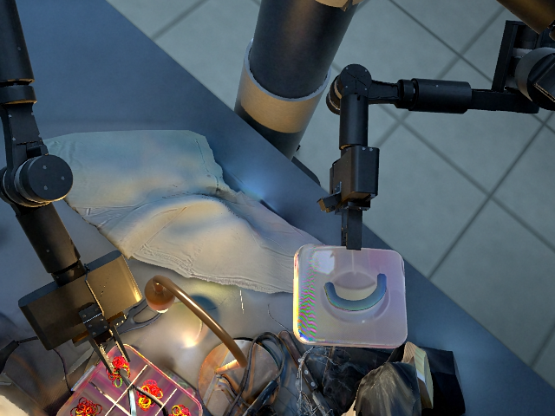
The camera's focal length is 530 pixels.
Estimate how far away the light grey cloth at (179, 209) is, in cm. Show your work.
Physical span ≈ 46.4 cm
Edges: (93, 131), (271, 293)
Span in the image = sqrt((271 - 93)^2 + (293 - 131)^2) = 241 px
Depth = focal length * physical span / span in the image = 530 * 46.4 / 241 = 102.0 cm
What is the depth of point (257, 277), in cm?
100.7
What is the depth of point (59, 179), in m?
0.644
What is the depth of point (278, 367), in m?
0.962
